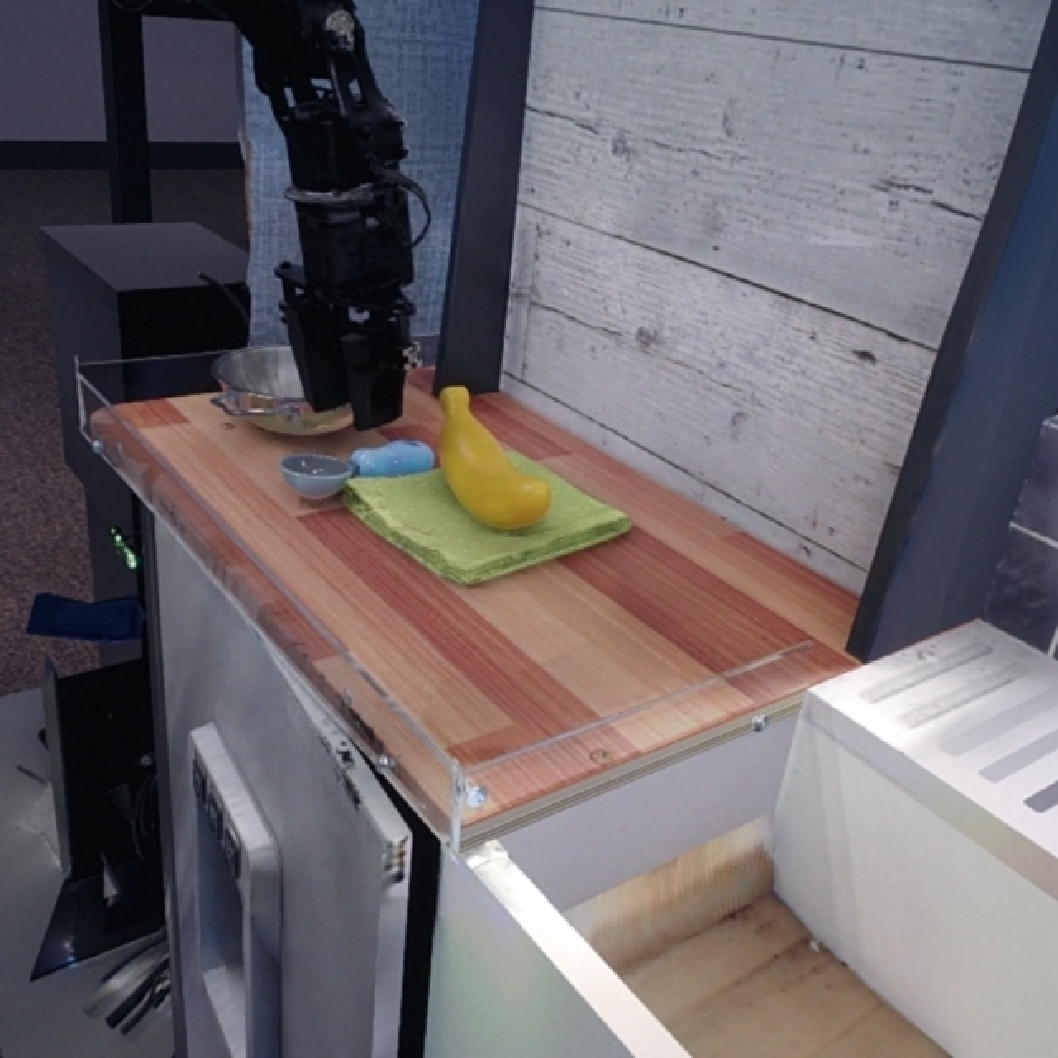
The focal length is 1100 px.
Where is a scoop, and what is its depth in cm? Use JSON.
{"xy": [318, 470], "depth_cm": 54.6}
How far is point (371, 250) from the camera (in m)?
0.496
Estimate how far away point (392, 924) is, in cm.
36.4
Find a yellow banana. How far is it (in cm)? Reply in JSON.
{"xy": [501, 490], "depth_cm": 49.3}
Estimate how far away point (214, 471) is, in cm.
55.4
